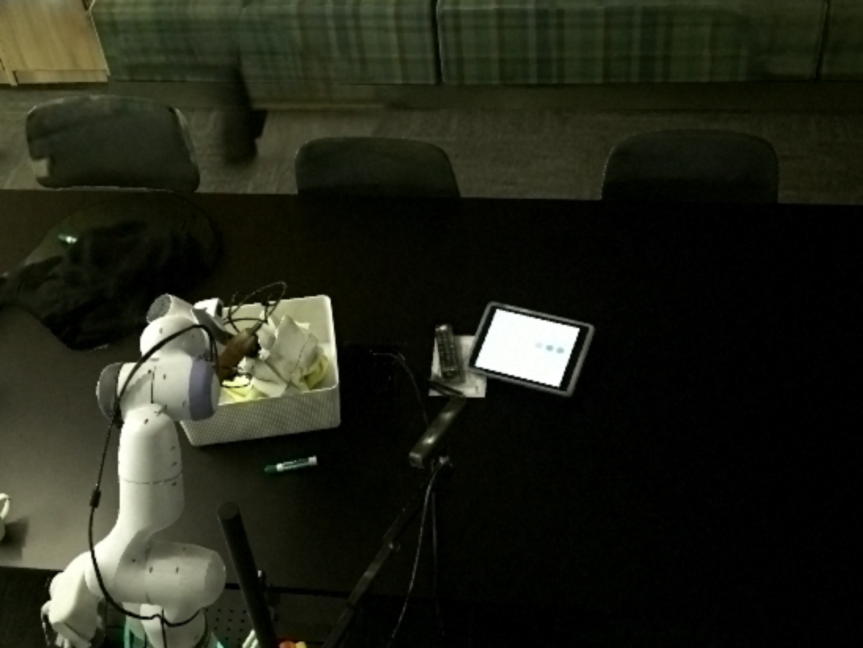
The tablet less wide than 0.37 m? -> Yes
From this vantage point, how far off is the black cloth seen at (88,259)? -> Somewhere near 3.55 m.
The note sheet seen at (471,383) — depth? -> Maybe 3.16 m.
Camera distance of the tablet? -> Looks like 3.15 m.
